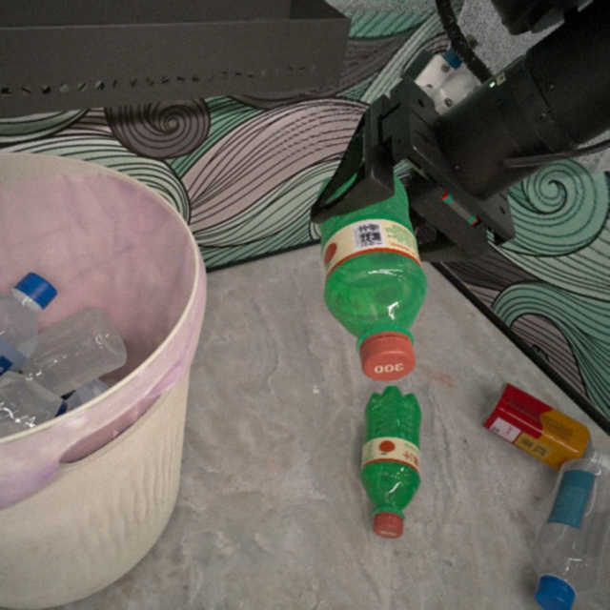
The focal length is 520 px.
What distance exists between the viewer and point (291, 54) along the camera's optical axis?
1.538 ft

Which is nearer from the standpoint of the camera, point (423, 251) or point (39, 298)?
point (423, 251)

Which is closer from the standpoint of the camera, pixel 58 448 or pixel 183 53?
pixel 58 448

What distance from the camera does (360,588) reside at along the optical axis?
49.3 cm

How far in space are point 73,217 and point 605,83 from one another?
38.8 centimetres

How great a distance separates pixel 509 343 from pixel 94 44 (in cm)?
63.7

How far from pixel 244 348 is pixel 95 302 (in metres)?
0.227

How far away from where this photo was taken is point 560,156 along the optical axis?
25.6cm

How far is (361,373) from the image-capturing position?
67.8 centimetres

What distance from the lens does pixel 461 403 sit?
666 mm

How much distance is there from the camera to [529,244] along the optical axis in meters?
0.781

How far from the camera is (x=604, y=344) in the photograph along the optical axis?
723 mm

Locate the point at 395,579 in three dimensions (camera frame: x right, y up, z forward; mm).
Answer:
(87, -266, 504)

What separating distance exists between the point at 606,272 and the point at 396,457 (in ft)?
1.326

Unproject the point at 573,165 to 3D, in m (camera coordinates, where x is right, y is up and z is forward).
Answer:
(0.357, 0.186, 0.692)

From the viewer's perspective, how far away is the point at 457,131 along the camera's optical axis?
0.279 meters
